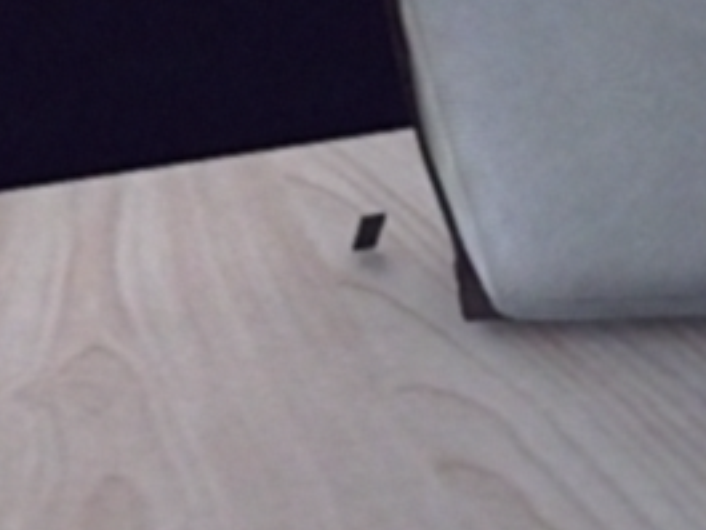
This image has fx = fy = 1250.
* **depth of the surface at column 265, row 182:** 16.1 inches
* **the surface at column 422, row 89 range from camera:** 10.2 inches
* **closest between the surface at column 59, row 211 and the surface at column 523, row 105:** the surface at column 523, row 105
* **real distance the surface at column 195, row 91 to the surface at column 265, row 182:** 40.7 inches
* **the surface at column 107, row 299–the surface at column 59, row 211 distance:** 3.9 inches
